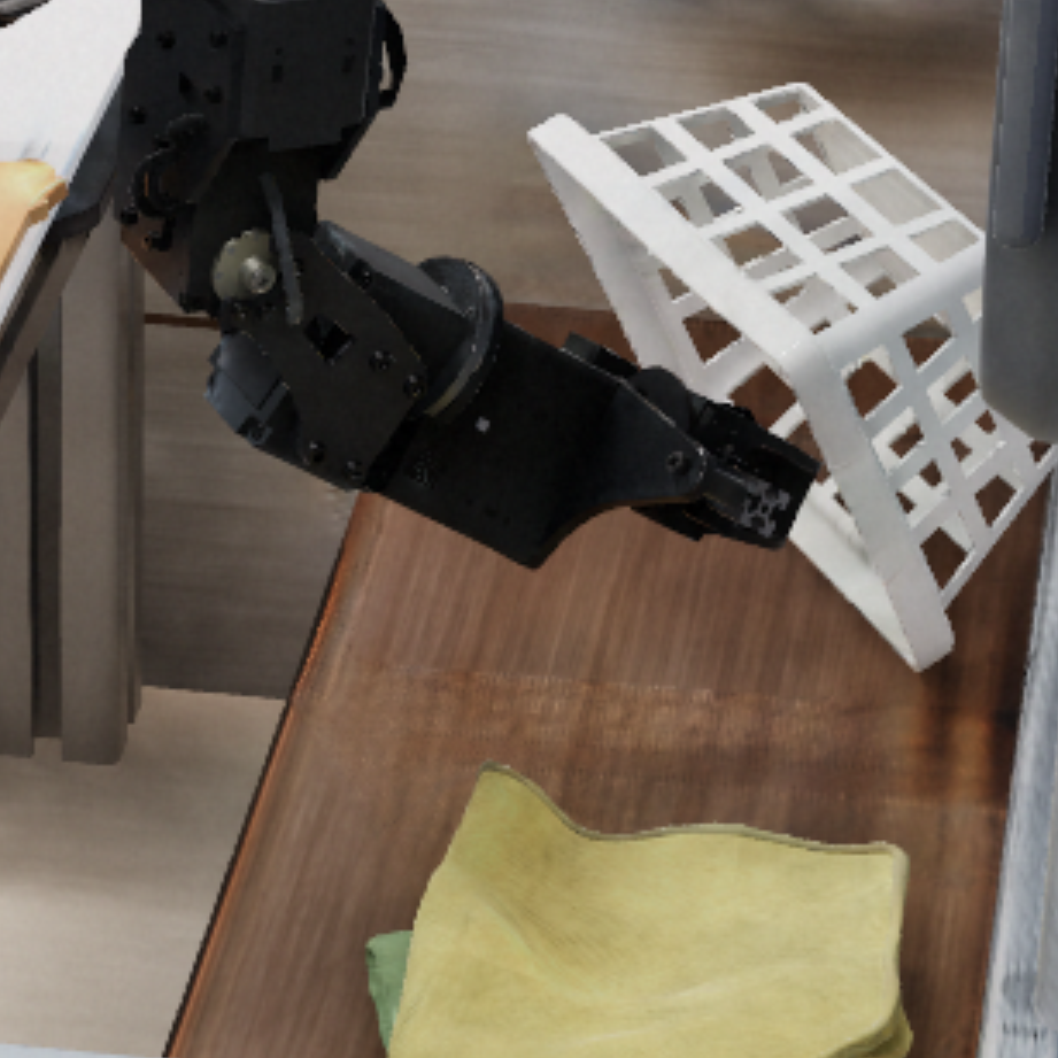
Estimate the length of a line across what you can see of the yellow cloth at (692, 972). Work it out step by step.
Actual size ≈ 10.5 cm
Edges: (417, 916), (905, 1016)
Apparent size = √((905 − 417)² + (1016 − 916)²) = 498 px
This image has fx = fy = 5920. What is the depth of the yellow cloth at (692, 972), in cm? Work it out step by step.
Distance from the camera = focal length × actual size ÷ apparent size = 5920 × 10.5 ÷ 498 = 124.8 cm
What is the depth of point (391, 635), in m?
1.419
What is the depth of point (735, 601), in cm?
143.6
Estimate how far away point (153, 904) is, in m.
1.561
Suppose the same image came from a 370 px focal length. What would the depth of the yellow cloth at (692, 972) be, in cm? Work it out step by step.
Distance from the camera = focal length × actual size ÷ apparent size = 370 × 10.5 ÷ 498 = 7.8 cm
